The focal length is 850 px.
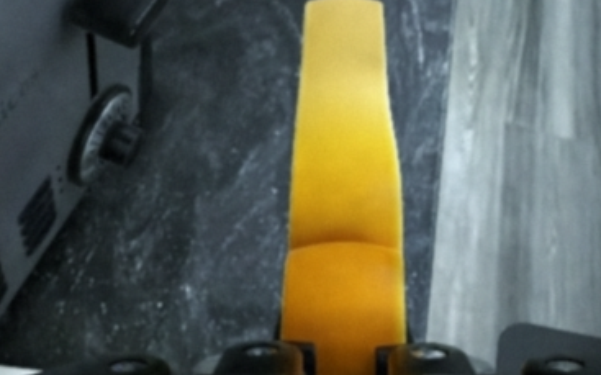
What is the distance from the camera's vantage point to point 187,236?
1.435ft

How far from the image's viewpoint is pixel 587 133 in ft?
5.390

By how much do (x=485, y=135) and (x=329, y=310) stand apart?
1.506m

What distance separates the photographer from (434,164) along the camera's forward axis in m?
0.485

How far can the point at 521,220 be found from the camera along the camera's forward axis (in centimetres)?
151.7

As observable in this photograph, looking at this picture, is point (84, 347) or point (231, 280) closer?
point (84, 347)

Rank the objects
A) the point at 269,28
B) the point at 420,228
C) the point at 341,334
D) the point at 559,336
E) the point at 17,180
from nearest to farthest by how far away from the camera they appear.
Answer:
the point at 341,334 < the point at 17,180 < the point at 420,228 < the point at 269,28 < the point at 559,336

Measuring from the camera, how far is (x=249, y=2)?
0.522 m

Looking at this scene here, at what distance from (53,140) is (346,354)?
9.78 inches

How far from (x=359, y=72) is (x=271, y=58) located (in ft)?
1.031

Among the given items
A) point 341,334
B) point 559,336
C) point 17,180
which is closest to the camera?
point 341,334

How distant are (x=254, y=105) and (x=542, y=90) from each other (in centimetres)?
130.7

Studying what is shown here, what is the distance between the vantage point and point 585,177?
1.589m

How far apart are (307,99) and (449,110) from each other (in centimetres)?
146.1

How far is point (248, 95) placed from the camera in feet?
1.598

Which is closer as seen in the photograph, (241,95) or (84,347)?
(84,347)

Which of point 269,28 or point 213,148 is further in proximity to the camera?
point 269,28

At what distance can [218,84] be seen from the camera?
48.8 centimetres

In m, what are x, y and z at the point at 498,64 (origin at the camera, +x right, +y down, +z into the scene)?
(0.400, -0.248, 1.693)

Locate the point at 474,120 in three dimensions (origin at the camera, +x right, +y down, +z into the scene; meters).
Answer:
(0.333, -0.129, 1.611)

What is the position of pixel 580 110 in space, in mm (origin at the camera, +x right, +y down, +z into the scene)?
(560, -154, 1669)

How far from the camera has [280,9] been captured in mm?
524

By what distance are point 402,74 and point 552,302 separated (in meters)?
1.036
